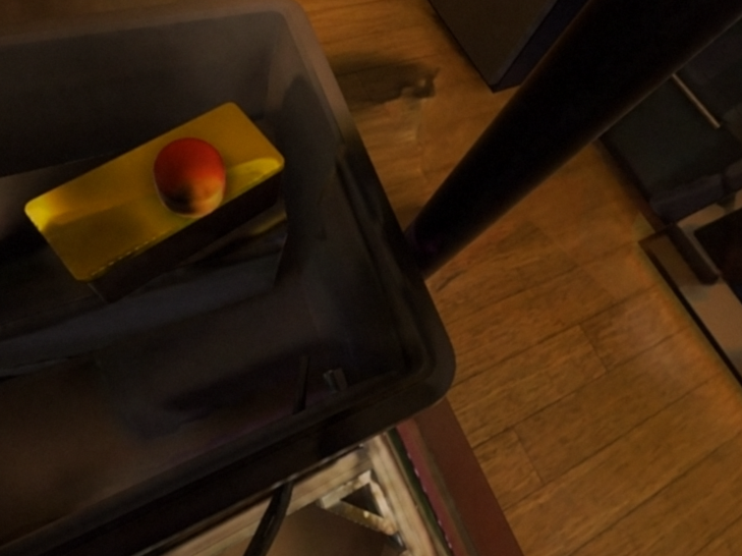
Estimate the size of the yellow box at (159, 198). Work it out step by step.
Real span ≈ 10.4 cm
Endpoints: (61, 259), (263, 135)
Span in pixels = √((263 − 61)² + (259 − 135)²) = 237 px
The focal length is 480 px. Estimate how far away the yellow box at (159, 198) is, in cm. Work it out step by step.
Distance = focal length × real span ÷ span in pixels = 480 × 10.4 ÷ 237 = 21.1 cm
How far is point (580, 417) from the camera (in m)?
1.175
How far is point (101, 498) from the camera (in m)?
0.299
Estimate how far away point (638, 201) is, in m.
1.483
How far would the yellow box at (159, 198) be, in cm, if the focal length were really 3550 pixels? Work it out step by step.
Distance = focal length × real span ÷ span in pixels = 3550 × 10.4 ÷ 237 = 155.8 cm
